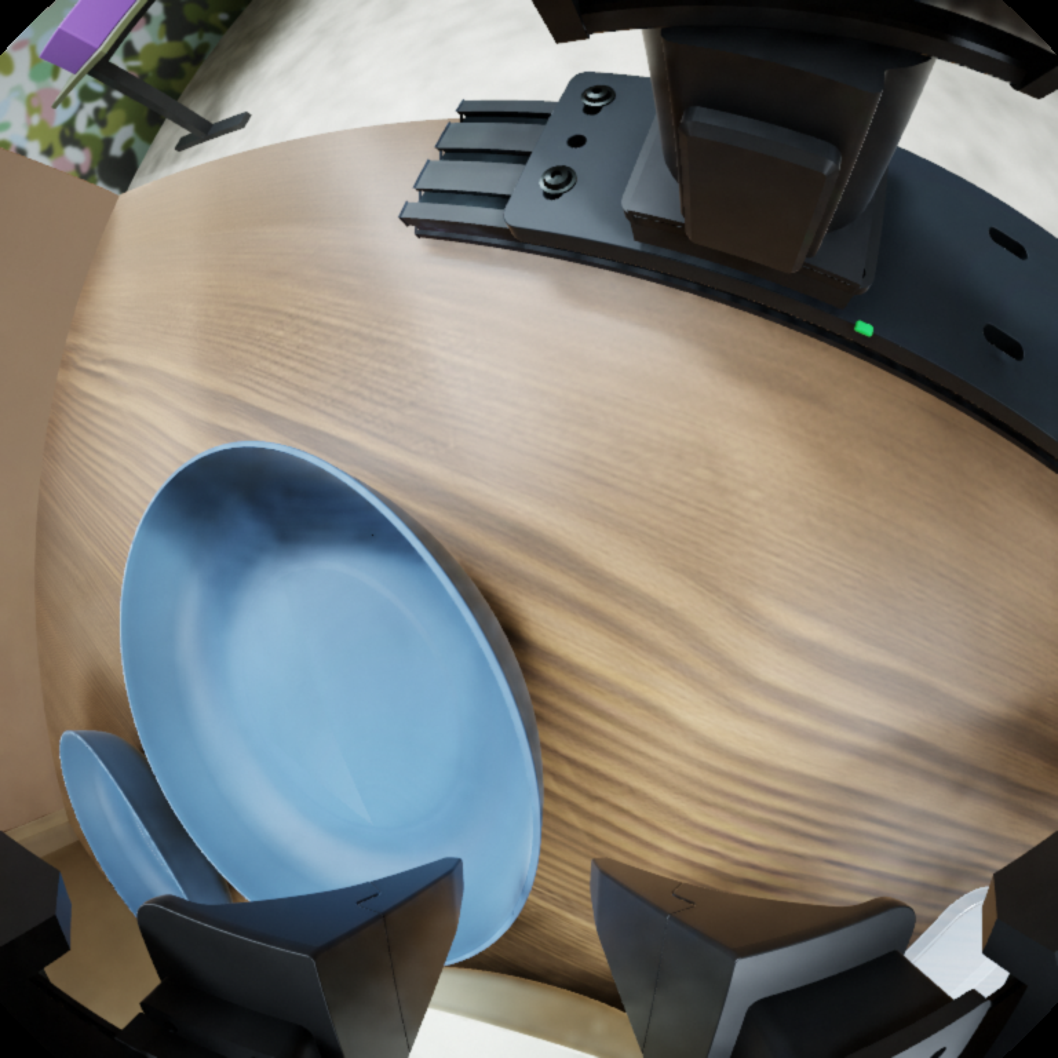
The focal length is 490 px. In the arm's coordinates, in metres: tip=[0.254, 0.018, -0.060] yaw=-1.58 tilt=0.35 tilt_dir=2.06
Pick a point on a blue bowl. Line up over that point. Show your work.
Blue bowl: pixel (374, 670)
Going straight down, the gripper lands at: (533, 859)
Offset right in the image ≈ -0.075 m
Offset up in the image ≈ 0.029 m
Image right, in the arm's axes = (cos(yaw), sin(yaw)) = (cos(-1.58), sin(-1.58)) = (-0.009, -1.000)
Image up, in the arm's axes = (-sin(yaw), cos(yaw)) = (1.000, -0.009)
Move = offset right · image right + offset up · image up = -0.075 · (-0.009, -1.000) + 0.029 · (1.000, -0.009) = (0.030, 0.075) m
Goal = tip + move = (0.254, 0.018) + (0.030, 0.075) = (0.284, 0.093) m
Length of the move = √(0.030² + 0.075²) = 0.081 m
Lined up before moving (within 0.02 m)? 0.081 ≥ 0.02, so no
